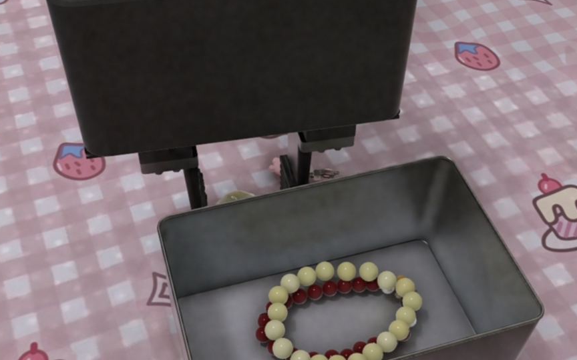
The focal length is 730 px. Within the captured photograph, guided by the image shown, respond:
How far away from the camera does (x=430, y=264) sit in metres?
0.397

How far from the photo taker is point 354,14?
293 millimetres

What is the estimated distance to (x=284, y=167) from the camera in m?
0.373

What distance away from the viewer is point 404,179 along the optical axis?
362 millimetres

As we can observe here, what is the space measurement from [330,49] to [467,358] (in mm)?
140

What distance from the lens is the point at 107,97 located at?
29.4 centimetres

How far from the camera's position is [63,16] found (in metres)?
0.268

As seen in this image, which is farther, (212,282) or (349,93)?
(212,282)

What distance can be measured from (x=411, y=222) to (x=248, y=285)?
0.307 ft

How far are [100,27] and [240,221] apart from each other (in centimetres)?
11.6

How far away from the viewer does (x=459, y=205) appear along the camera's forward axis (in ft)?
1.174

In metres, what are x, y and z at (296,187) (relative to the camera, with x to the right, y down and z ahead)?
(0.004, 0.004, 0.340)

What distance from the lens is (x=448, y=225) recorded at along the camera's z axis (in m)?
0.375

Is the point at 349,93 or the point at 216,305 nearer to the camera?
the point at 349,93

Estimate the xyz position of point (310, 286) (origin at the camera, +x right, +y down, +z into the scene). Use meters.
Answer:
(0.011, 0.054, 0.374)

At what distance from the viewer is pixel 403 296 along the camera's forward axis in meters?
0.367

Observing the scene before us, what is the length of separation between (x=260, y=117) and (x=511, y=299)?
0.451 feet

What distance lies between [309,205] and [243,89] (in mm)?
75

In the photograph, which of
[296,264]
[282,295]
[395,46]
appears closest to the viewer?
[395,46]

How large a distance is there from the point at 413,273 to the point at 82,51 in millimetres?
209

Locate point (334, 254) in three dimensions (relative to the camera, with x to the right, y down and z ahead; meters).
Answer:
(0.025, 0.040, 0.393)

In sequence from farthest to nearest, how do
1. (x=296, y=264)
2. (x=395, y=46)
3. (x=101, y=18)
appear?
(x=296, y=264) > (x=395, y=46) > (x=101, y=18)

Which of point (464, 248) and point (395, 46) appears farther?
point (464, 248)
